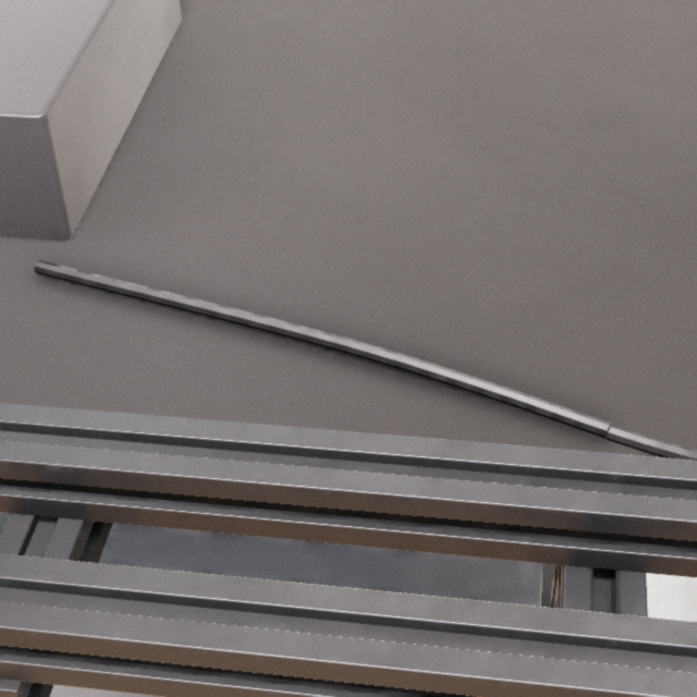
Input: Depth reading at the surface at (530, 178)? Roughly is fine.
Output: 64 centimeters
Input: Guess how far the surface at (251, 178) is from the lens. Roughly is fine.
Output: 65 centimeters
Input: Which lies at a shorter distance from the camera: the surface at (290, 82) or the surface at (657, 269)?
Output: the surface at (657, 269)
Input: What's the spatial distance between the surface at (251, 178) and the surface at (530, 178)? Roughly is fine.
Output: 14 centimeters
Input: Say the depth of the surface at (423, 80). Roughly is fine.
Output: 72 centimeters
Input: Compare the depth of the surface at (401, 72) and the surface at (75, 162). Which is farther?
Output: the surface at (401, 72)
